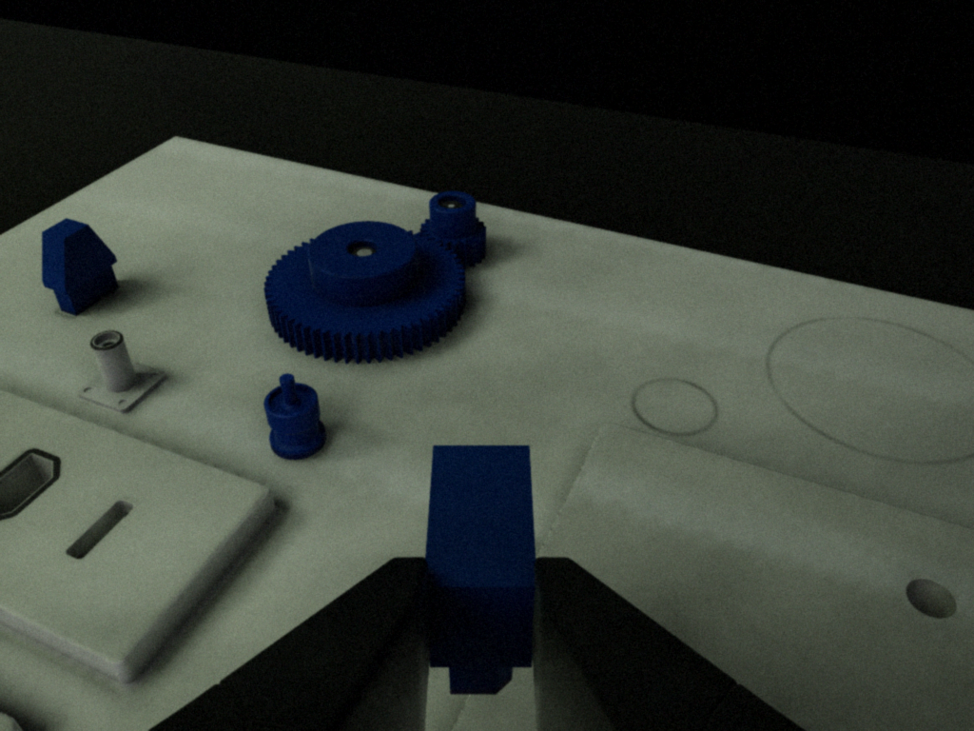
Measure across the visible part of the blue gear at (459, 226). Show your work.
Actual size ~ 2.5 cm
Opposite edges: (429, 202), (485, 247)
Size in the image = sqrt((485 - 429)**2 + (247 - 202)**2) = 72 px
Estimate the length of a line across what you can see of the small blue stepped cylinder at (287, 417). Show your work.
Actual size ~ 1.3 cm
Opposite edges: (267, 421), (320, 411)
Size in the image = sqrt((320 - 267)**2 + (421 - 411)**2) = 54 px
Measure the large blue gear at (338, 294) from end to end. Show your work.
Actual size ~ 6.0 cm
Opposite edges: (266, 301), (464, 283)
Size in the image = sqrt((464 - 266)**2 + (301 - 283)**2) = 199 px
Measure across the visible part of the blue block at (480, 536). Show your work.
Actual size ~ 3.2 cm
Opposite edges: (480, 445), (480, 694)
Size in the image = 694 - 445 = 249 px
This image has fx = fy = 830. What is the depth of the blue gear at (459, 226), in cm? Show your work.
Depth = focal length * actual size / size in the image = 830 * 2.5 / 72 = 28.8 cm
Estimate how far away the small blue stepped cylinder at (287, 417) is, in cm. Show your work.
Depth = focal length * actual size / size in the image = 830 * 1.3 / 54 = 20.0 cm
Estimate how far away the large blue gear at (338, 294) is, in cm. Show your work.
Depth = focal length * actual size / size in the image = 830 * 6.0 / 199 = 25.0 cm
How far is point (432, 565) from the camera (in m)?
0.090
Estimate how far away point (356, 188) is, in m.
0.325
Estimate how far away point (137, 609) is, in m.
0.166
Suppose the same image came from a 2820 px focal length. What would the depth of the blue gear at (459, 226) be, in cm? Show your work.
Depth = focal length * actual size / size in the image = 2820 * 2.5 / 72 = 97.9 cm
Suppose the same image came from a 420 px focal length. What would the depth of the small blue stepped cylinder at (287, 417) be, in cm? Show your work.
Depth = focal length * actual size / size in the image = 420 * 1.3 / 54 = 10.1 cm
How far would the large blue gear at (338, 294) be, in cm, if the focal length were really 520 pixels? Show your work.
Depth = focal length * actual size / size in the image = 520 * 6.0 / 199 = 15.7 cm
